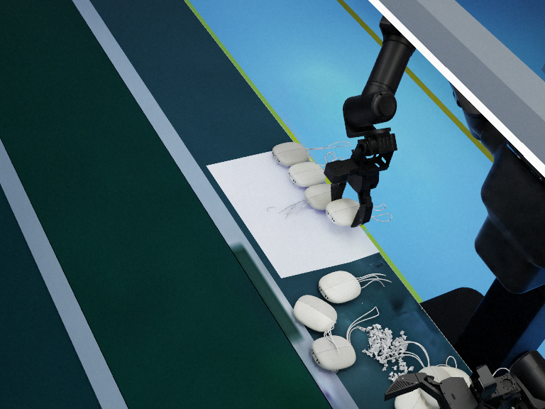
In this image, the depth of point (135, 307) is roughly 180 cm.
Point (498, 295) sits 212 cm from the camera.
Of point (41, 68) and point (340, 300), the more distant from the viewpoint is point (41, 68).
The z-distance from the camera to point (39, 145) is 210 cm.
A string stretched from point (199, 232) to point (135, 307) would measure 28 cm.
The 3D distance between point (498, 295) and point (41, 68) comes to 143 cm.
